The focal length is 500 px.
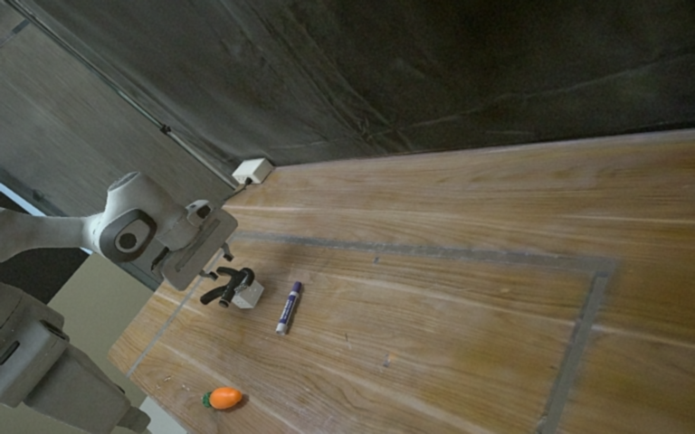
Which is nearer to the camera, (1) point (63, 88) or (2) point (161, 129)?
(2) point (161, 129)

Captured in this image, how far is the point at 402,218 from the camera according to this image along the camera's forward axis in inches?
39.81

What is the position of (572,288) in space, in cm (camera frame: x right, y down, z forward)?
(30.3, 9.7, 67.4)

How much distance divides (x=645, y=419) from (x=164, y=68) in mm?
1331

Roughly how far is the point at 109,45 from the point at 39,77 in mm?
1243

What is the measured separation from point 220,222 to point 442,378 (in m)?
0.625

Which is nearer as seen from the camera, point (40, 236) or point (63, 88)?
point (40, 236)

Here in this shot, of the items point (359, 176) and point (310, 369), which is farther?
point (359, 176)

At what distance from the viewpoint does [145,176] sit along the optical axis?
1002 mm

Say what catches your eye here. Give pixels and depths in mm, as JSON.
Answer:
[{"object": "orange toy carrot", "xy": [227, 398], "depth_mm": 919}, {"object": "black grip strengthener", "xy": [225, 301], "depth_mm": 1084}, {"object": "white power outlet box", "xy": [247, 171], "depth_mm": 1589}]

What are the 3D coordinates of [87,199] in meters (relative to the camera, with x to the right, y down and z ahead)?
(-1.297, -0.088, 2.494)

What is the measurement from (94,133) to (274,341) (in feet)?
6.545

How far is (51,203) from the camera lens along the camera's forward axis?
239.4 cm

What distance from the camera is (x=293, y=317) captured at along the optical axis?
101.1cm

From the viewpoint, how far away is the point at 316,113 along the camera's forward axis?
121.1 centimetres

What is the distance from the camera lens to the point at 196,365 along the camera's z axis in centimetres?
111.2

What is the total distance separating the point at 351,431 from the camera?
739 millimetres

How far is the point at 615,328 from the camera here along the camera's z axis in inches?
23.77
